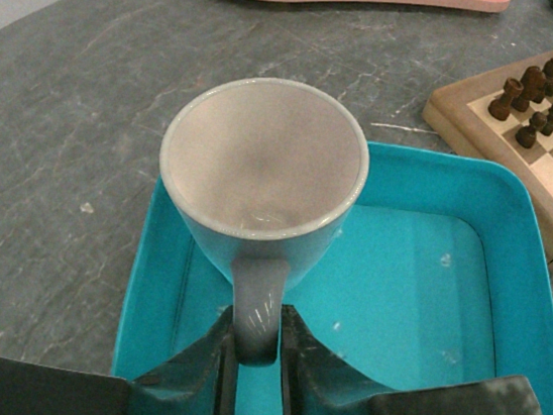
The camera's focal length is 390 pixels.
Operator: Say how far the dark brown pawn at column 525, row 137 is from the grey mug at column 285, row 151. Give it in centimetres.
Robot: 17.9 centimetres
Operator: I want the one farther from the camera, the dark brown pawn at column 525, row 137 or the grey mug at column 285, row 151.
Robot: the dark brown pawn
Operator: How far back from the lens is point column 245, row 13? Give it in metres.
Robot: 0.342 metres
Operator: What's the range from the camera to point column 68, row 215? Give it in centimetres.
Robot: 21.8 centimetres
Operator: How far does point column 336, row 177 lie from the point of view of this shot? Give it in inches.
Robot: 6.1 inches
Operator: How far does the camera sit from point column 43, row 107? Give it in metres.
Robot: 0.269 metres
